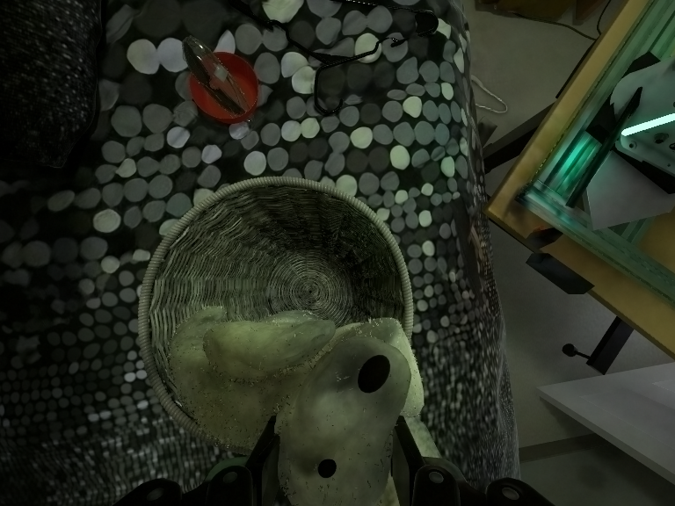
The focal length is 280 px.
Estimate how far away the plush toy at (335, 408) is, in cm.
17.2
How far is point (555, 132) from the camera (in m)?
0.563
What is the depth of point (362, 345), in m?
0.114
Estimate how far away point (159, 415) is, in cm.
53.4
